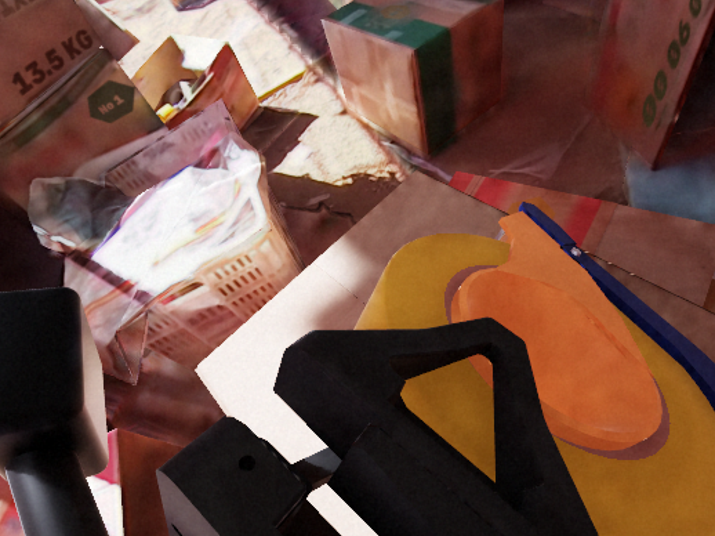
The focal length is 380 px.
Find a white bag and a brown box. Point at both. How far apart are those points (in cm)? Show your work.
White bag: pixel (228, 185), depth: about 69.0 cm
Brown box: pixel (391, 68), depth: about 94.3 cm
Offset in the image plane: about 50.3 cm
Depth offset = 94.3 - 69.0 = 25.3 cm
Distance = sqrt(offset in the image plane^2 + depth offset^2) = sqrt(50.3^2 + 25.3^2) = 56.3 cm
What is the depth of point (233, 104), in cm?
138.2
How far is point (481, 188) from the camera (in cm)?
67.7
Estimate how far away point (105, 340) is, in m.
0.665
